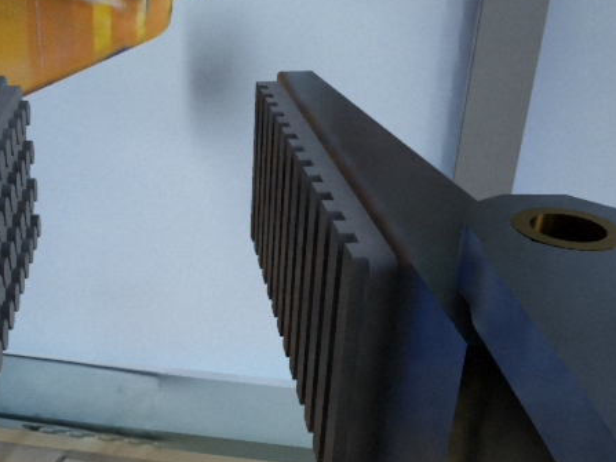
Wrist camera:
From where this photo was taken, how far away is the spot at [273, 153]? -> 8.8cm.
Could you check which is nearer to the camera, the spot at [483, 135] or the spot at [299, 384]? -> The spot at [299, 384].
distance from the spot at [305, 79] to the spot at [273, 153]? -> 1.5cm.
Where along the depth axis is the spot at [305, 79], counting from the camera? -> 9.8cm.
